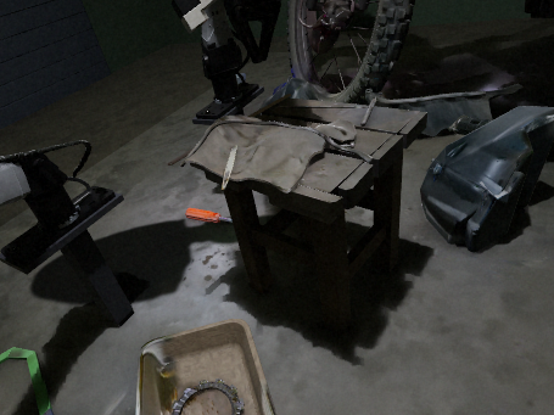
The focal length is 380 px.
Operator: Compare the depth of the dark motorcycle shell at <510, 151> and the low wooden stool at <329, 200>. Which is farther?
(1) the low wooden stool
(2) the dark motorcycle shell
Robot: (2)
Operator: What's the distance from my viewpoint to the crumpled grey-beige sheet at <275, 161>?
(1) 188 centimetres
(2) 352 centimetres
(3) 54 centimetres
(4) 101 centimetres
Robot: (3)
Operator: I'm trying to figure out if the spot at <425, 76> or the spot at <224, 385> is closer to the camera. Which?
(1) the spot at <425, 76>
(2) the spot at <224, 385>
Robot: (2)
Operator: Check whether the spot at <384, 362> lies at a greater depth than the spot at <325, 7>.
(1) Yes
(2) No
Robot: (2)
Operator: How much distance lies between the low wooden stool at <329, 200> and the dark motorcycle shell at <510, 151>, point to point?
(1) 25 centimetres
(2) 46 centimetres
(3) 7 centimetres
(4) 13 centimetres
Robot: (2)
